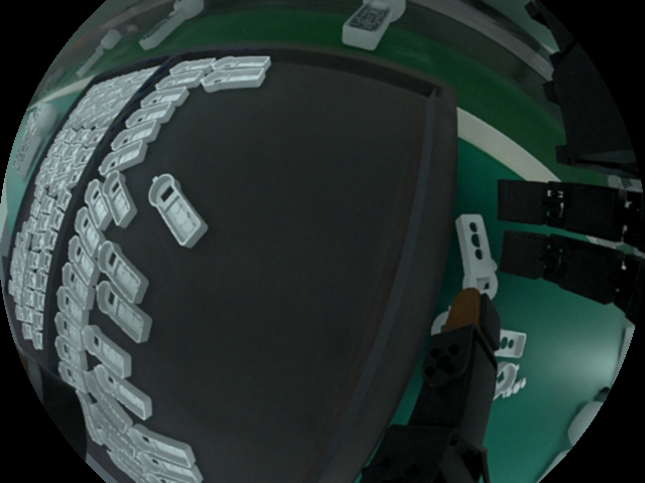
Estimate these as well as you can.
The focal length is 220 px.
Question: Say the depth of the plastic cover at (x=127, y=286). Measure in centimetres. Tell me briefly.
Answer: Roughly 10.2 centimetres from the viewpoint.

Question: Quick one: depth of point (x=156, y=82)? Measure in centimetres. Tell me briefly.
Answer: Maybe 13.7 centimetres.

Question: Distance from point (x=302, y=374) to the plastic cover at (x=127, y=286)? Measure in centimetres. Tell me briefly.
Answer: I'd say 12.0 centimetres.

Question: What's the range from the camera to point (x=323, y=269)? Measure in centimetres. Tell me briefly.
Answer: About 10.9 centimetres from the camera.

Question: What is the distance between the camera and point (x=213, y=305)? Measure in centimetres. Tell me briefly.
Answer: Looks like 10.4 centimetres.

Question: Point (x=417, y=299) or point (x=400, y=195), farther from camera? Tell me briefly.
Answer: It's point (x=400, y=195).

Question: how far between point (x=417, y=299) and point (x=314, y=375)
Measure in centimetres. Tell me briefly.
Answer: They're about 6.2 centimetres apart.

Question: Give me the depth of point (x=314, y=375). Measure in centimetres. Tell me briefly.
Answer: The camera is 9.7 centimetres from point (x=314, y=375).

